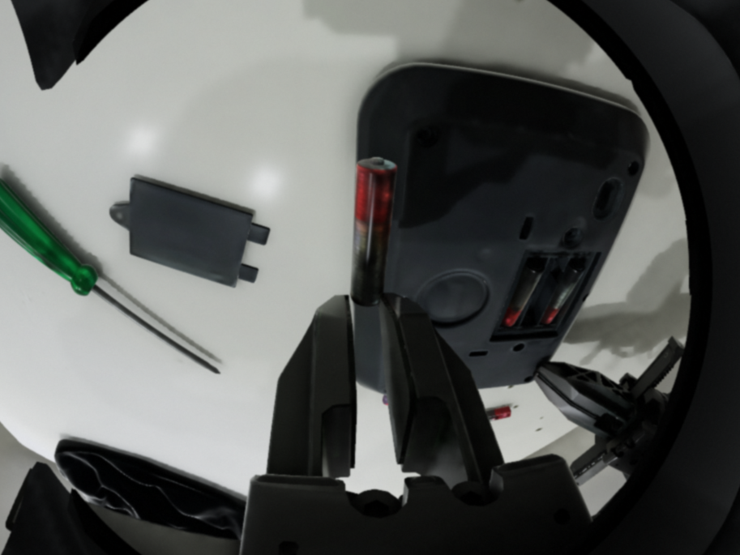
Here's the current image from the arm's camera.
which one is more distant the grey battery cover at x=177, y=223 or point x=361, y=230 The grey battery cover at x=177, y=223.
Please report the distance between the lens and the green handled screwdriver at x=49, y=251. 127 mm.
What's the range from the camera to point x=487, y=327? 164 mm.
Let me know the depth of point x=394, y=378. 77 mm.
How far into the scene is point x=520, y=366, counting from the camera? 191 mm.
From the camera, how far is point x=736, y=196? 10 mm.
